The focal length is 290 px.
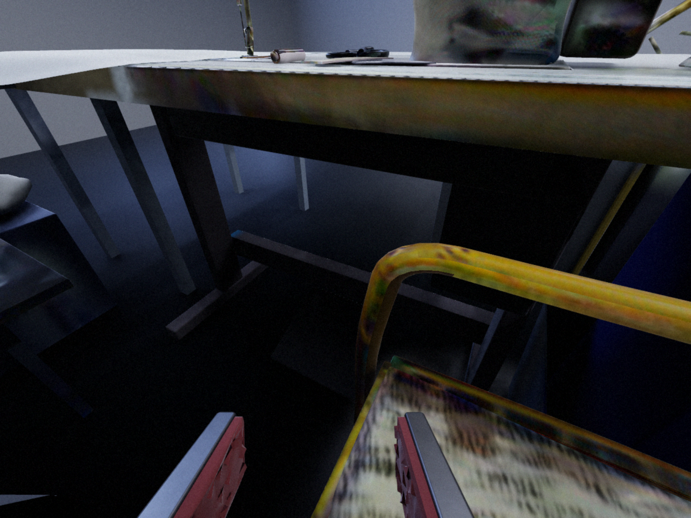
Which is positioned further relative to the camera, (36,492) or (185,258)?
(185,258)

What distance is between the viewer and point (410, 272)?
19.7 cm

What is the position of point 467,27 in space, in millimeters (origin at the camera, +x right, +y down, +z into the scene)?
(118, -223, 280)

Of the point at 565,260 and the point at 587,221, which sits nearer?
the point at 587,221

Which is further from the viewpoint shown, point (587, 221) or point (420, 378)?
point (587, 221)

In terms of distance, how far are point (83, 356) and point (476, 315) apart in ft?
3.743

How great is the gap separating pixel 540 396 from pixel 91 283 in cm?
126.0

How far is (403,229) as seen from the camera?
1.475m

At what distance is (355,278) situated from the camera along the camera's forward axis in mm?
825

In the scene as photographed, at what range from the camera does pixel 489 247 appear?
0.373 metres

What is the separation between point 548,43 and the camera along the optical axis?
10.24 inches

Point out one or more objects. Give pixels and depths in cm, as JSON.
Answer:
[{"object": "brown handled awl", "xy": [293, 56], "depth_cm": 34.6}]

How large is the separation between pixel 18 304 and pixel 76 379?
478 mm

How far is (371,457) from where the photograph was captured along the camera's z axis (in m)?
0.212

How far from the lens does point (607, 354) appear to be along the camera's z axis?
19.54 inches

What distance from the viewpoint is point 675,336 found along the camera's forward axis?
14.4 centimetres

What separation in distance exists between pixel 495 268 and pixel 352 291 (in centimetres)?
69.3

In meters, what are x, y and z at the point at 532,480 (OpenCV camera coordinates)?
(0.126, 0.150, 0.196)
